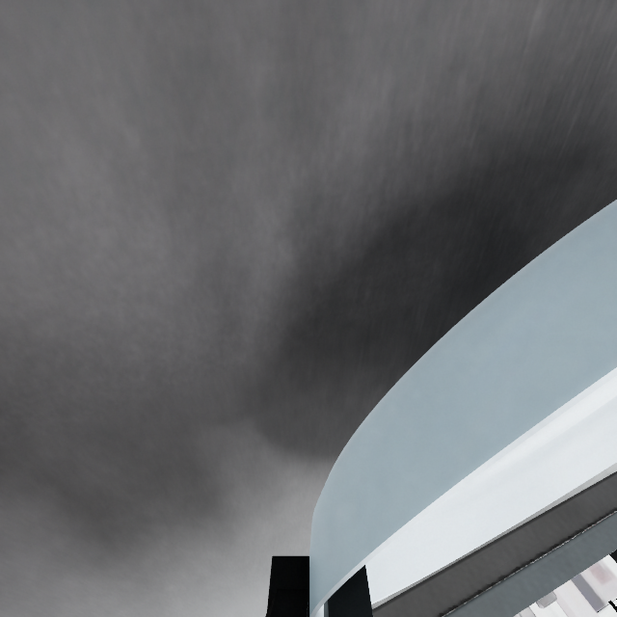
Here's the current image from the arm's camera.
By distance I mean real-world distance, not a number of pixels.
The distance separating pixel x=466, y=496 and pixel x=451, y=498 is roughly 1 cm.
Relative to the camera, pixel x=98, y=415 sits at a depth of 12 cm.
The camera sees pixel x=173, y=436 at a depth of 14 cm.
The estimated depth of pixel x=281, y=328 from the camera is 13 cm.
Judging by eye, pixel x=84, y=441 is 12 cm from the camera.
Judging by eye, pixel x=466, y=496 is 18 cm from the camera.
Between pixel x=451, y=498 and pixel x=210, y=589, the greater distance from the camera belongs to pixel x=210, y=589.
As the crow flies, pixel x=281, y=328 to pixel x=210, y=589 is 21 cm.
